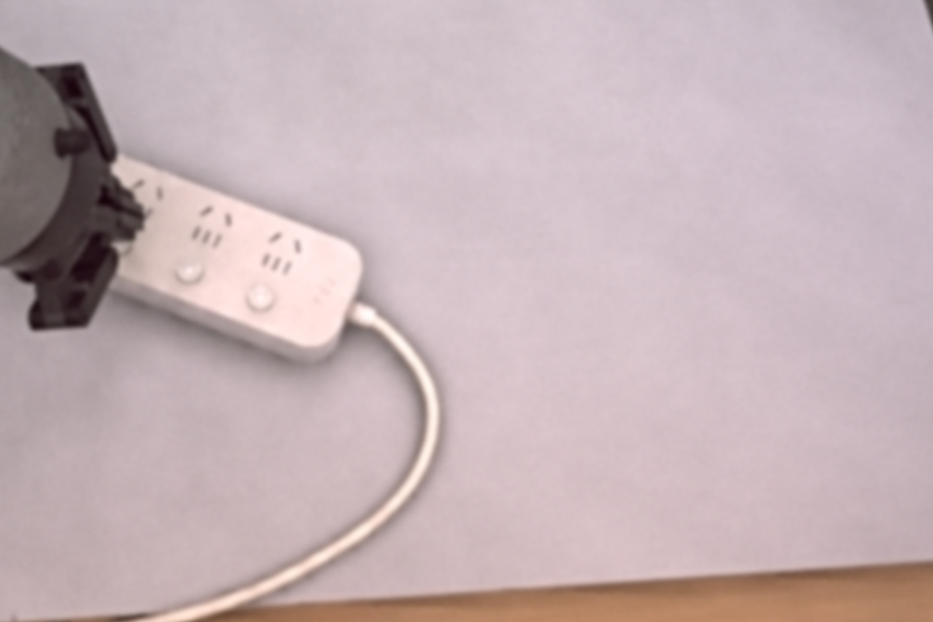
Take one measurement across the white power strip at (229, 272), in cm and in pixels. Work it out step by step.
Physical span ≈ 7.2 cm
Edge pixels: (209, 326), (254, 207)
Span in the image = √((254 - 209)² + (326 - 207)²) = 127 px
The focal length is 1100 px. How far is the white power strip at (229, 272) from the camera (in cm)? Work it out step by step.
Depth = focal length × physical span / span in the image = 1100 × 7.2 / 127 = 62.4 cm
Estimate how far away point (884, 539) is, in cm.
62.6
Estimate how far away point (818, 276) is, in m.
0.690
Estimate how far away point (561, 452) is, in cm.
62.4
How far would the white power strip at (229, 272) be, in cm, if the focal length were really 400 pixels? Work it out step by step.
Depth = focal length × physical span / span in the image = 400 × 7.2 / 127 = 22.7 cm
